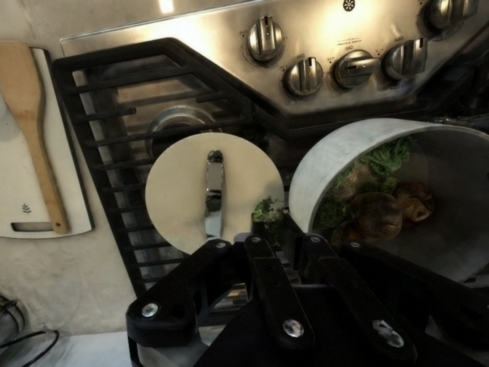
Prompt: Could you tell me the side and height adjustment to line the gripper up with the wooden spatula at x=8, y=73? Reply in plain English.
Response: Shift 0.329 metres left and 0.132 metres up.

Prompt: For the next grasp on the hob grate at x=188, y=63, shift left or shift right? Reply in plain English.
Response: Looks like left.

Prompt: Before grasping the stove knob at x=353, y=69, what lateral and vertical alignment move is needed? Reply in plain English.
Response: Go 0.120 metres right and 0.128 metres up.

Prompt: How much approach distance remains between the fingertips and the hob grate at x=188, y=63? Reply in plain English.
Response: Approx. 0.157 metres.

